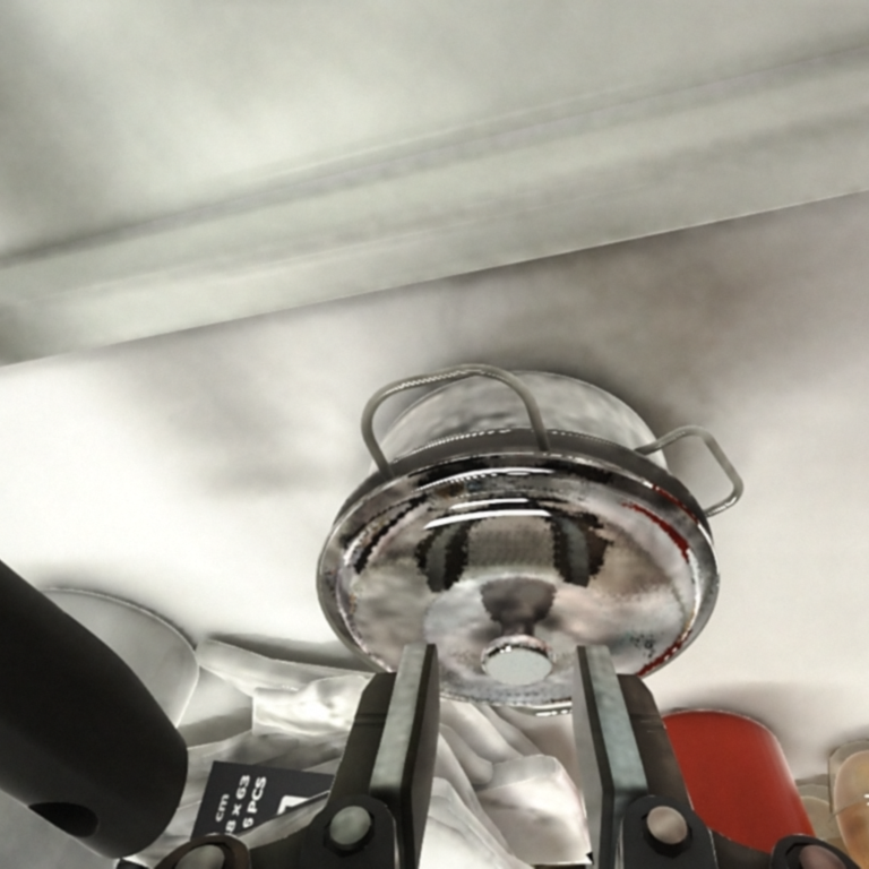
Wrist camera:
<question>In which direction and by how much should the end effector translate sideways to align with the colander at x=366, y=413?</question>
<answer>2.8 cm to the left or so.</answer>
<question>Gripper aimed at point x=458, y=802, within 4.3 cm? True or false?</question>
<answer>false</answer>
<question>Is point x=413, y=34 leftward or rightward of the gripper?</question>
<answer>For point x=413, y=34, it's left.</answer>
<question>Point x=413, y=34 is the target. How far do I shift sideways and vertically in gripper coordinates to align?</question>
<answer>To line the gripper up with point x=413, y=34 in its own frame, it should move 1.7 cm to the left and 12.8 cm up.</answer>
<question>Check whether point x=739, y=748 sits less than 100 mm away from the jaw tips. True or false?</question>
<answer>false</answer>
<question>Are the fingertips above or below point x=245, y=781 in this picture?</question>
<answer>In the picture, the fingertips are above point x=245, y=781.</answer>
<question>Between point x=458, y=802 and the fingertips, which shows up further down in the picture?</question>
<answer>In the picture, point x=458, y=802 appears further down.</answer>
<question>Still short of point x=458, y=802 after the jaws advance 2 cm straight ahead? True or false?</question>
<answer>true</answer>
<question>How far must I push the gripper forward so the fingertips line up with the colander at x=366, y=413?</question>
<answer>0.9 cm or so.</answer>
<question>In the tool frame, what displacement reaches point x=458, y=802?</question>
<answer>Shift 1.6 cm to the left, 10.3 cm down and 5.9 cm forward.</answer>
